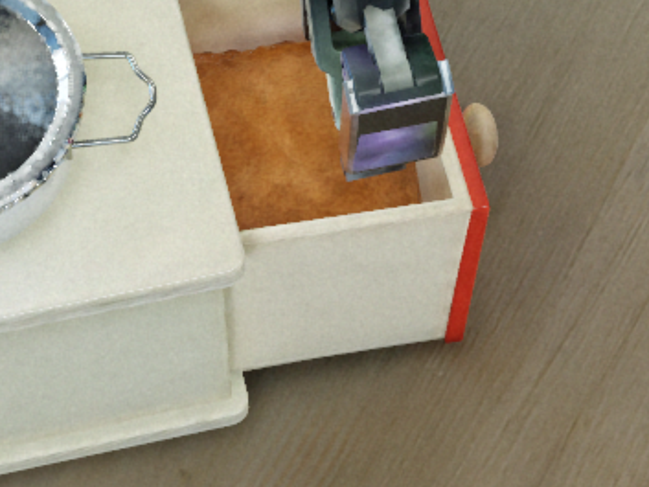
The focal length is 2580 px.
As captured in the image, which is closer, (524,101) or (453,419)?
(453,419)

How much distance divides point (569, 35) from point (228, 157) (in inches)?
7.12

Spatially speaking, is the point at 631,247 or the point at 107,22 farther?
the point at 631,247

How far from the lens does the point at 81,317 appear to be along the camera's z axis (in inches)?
33.22

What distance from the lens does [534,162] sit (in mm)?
980

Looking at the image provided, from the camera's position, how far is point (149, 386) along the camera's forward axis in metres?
0.895

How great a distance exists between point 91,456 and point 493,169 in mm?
190

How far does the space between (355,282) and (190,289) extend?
78 millimetres

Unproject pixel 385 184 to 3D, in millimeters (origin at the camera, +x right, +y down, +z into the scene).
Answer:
(21, -21, 900)

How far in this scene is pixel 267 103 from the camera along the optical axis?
90.8cm

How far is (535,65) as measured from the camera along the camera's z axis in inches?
39.48

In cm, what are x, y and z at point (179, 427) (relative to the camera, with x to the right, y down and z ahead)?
(-5.1, 6.5, 91.4)

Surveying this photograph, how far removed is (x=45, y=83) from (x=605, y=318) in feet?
0.782

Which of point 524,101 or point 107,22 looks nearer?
point 107,22

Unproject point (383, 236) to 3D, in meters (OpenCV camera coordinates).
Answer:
(0.020, -0.002, 0.864)

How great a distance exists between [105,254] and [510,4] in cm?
25.5

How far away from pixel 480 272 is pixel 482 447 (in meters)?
0.072

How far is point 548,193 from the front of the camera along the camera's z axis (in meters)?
0.973

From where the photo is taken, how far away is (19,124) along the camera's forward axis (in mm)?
821

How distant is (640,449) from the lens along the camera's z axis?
917 mm

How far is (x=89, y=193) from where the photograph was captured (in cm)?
84.4
